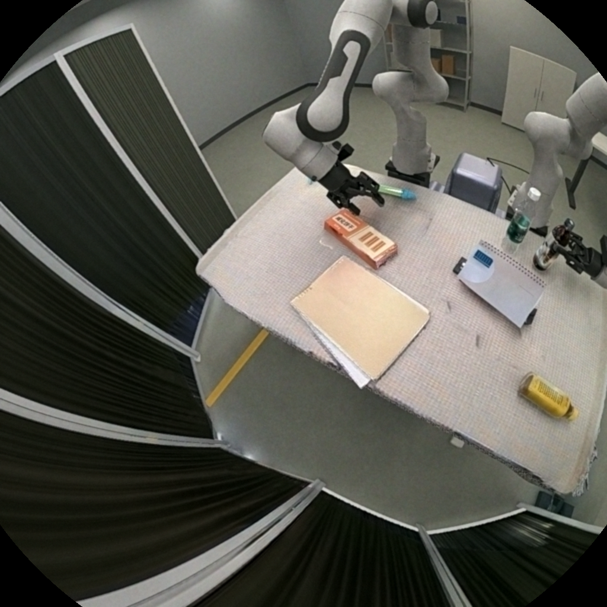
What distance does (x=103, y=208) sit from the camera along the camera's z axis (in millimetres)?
829

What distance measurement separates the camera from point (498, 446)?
396 millimetres

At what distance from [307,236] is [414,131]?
0.53m

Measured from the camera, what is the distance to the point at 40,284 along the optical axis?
0.54 metres

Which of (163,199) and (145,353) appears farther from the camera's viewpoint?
(163,199)

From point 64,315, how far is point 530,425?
54.93 inches

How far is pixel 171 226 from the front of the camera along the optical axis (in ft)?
4.12

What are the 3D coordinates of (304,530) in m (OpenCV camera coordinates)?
(0.004, 0.611, 0.509)

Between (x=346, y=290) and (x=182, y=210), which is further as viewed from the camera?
(x=182, y=210)

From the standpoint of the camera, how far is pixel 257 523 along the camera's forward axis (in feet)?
1.42

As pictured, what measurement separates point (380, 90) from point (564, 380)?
984 millimetres

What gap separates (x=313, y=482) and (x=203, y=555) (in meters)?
0.84

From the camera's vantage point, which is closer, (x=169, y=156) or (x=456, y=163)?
(x=456, y=163)

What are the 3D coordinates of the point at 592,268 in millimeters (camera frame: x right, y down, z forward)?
(769, -94, 371)

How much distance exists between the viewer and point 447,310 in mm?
582

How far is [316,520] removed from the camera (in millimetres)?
602

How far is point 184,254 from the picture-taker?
4.544 ft
